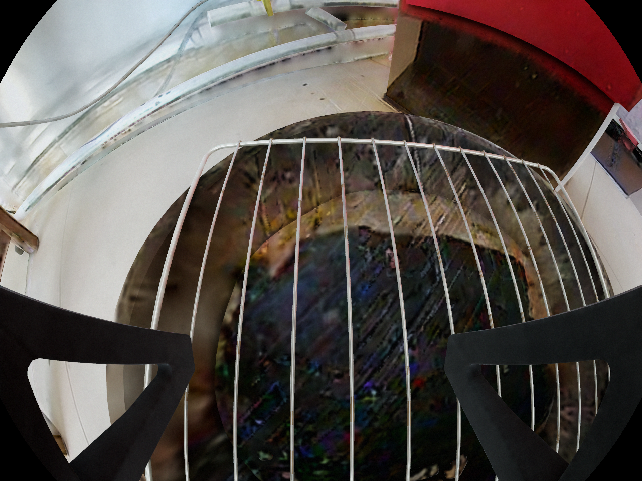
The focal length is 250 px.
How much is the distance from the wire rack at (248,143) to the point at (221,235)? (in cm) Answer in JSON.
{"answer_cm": 6.8}
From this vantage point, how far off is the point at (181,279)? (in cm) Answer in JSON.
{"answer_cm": 13.9}
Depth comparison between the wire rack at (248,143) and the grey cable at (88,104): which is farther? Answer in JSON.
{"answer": "grey cable"}
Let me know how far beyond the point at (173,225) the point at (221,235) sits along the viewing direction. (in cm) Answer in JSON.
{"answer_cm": 3.1}
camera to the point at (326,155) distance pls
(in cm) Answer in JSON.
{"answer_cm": 19.0}
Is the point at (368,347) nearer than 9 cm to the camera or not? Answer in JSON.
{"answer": false}
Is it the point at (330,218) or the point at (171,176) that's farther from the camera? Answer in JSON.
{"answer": "point at (171,176)"}
